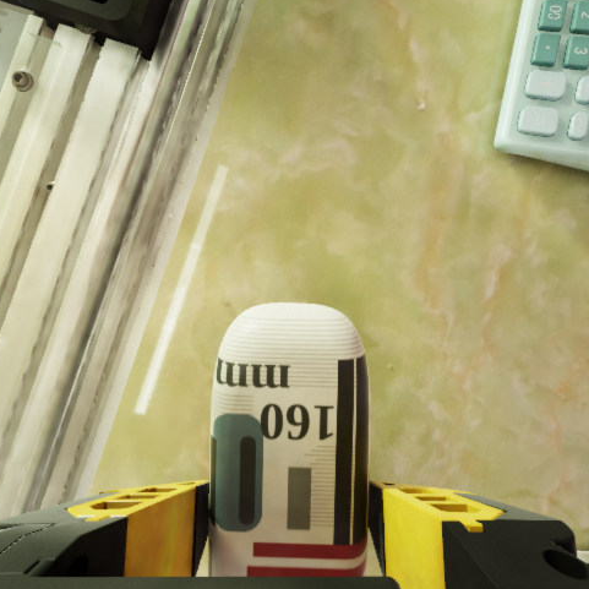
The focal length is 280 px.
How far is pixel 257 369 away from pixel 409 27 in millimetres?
223

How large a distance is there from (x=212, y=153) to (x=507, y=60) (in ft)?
0.638

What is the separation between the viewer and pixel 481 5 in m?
0.170

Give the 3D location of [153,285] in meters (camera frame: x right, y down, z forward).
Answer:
(-0.094, -0.006, 0.184)

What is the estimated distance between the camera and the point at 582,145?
0.500 ft

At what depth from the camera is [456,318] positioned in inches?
6.67

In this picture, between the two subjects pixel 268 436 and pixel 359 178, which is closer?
pixel 268 436

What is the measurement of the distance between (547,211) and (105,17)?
273 millimetres

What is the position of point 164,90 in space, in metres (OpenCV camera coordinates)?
(-0.082, -0.130, 0.172)

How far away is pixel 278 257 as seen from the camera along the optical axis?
0.167m

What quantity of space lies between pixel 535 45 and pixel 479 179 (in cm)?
7.7

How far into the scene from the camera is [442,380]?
169mm

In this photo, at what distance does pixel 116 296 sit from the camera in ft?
0.603

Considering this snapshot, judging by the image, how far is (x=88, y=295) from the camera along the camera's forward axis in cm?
16.8

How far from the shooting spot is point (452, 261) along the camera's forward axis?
0.169 meters

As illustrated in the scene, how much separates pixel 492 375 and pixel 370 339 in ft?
0.257

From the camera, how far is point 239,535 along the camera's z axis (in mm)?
96

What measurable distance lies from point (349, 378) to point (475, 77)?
0.205 m

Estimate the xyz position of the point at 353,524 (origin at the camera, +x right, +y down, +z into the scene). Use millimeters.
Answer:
(20, 77, 95)

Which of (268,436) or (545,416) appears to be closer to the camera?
(268,436)
